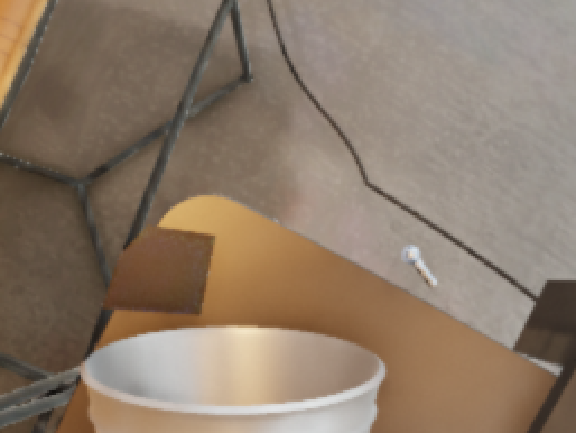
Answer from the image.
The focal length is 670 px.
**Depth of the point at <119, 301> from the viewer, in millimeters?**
201

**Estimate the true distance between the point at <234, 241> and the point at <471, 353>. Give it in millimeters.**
86

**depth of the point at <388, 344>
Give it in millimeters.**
209

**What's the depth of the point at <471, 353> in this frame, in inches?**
8.3

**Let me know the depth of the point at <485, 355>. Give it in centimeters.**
21.1

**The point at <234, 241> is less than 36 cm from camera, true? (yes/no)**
yes

